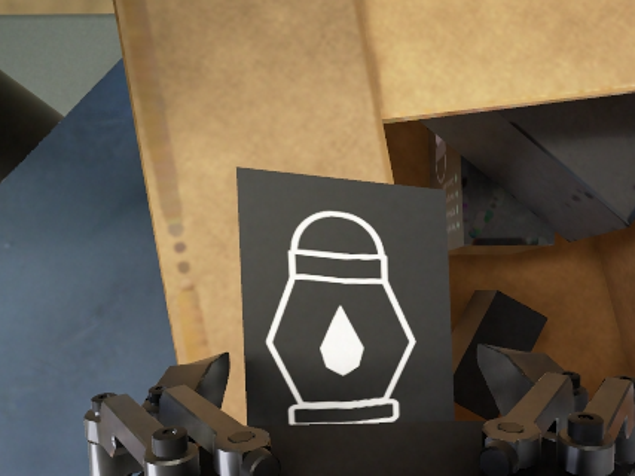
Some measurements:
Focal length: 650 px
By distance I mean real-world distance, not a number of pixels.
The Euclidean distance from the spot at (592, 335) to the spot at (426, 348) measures 41.4 centimeters.
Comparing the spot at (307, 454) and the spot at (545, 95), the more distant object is the spot at (545, 95).
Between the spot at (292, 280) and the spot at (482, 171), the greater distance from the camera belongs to the spot at (482, 171).
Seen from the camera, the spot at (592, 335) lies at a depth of 57.9 centimeters.
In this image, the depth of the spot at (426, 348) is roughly 22.6 centimeters.
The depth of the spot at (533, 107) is 39.8 centimeters.
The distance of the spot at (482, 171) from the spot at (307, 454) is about 38.9 centimeters.
